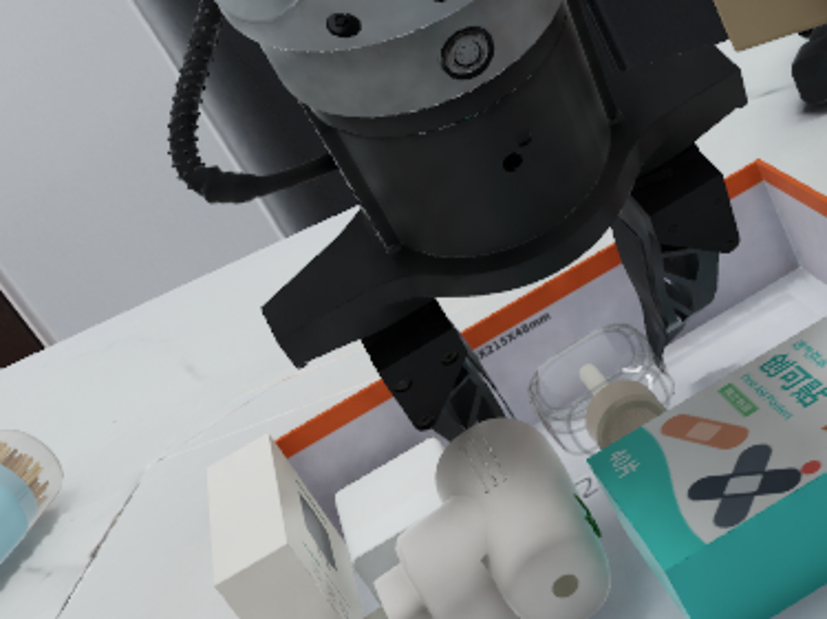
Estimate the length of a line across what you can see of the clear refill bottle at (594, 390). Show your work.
Actual size ≈ 4.5 cm
Edge pixels: (542, 423), (656, 352)
Apparent size = sqrt((656 - 542)^2 + (423 - 352)^2) = 134 px
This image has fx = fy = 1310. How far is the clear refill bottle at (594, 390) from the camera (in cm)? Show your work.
Depth = focal length * actual size / apparent size = 1310 * 4.5 / 134 = 44.0 cm
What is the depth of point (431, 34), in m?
0.278
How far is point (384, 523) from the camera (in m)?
0.419
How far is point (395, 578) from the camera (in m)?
0.370
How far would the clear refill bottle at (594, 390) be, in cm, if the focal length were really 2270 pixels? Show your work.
Depth = focal length * actual size / apparent size = 2270 * 4.5 / 134 = 76.2 cm
